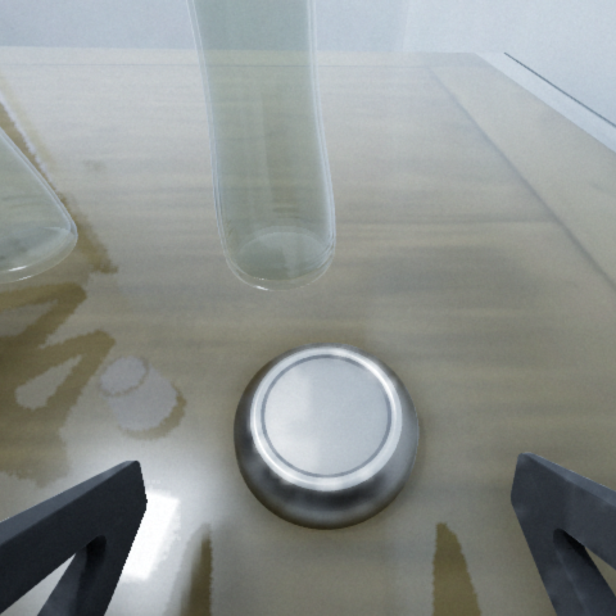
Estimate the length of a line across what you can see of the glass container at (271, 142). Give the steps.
Actual size ≈ 4.4 cm
Edge pixels: (209, 148), (324, 137)
Size in pixels = √((324 − 209)² + (148 − 137)²) = 116 px
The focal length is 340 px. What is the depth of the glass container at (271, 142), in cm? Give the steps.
Depth = focal length × actual size / size in pixels = 340 × 4.4 / 116 = 12.9 cm
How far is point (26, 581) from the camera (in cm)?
5.1
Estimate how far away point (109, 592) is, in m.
0.07
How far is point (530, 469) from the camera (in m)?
0.07
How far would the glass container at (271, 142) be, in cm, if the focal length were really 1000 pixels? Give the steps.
Depth = focal length × actual size / size in pixels = 1000 × 4.4 / 116 = 37.9 cm
